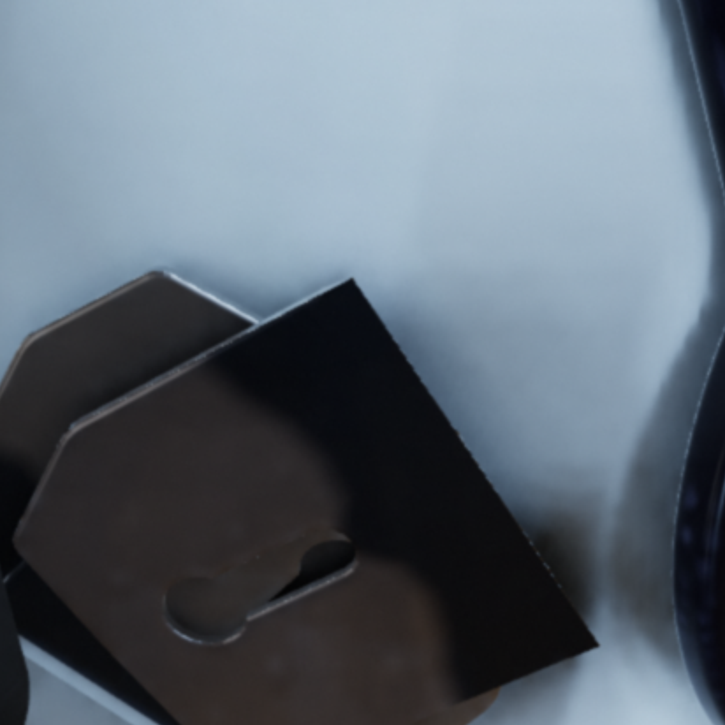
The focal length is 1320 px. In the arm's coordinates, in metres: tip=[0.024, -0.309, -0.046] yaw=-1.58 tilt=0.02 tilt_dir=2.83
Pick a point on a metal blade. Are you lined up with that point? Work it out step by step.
Metal blade: at (428, 632)
Spot straight below the gripper: (464, 310)
Error right in the image ≈ -0.005 m
Error up in the image ≈ -0.032 m
Image right, in the arm's axes = (cos(yaw), sin(yaw)) = (cos(-1.58), sin(-1.58)) = (-0.009, -1.000)
Image up, in the arm's axes = (-sin(yaw), cos(yaw)) = (1.000, -0.009)
Move = error right · image right + error up · image up = -0.005 · (-0.009, -1.000) + (-0.032) · (1.000, -0.009) = (-0.032, 0.005) m
Goal = tip + move = (0.024, -0.309) + (-0.032, 0.005) = (-0.008, -0.304) m
Distance to move = √((-0.032)² + 0.005²) = 0.032 m
Lined up (within 0.02 m)? 0.032 ≥ 0.02, so no
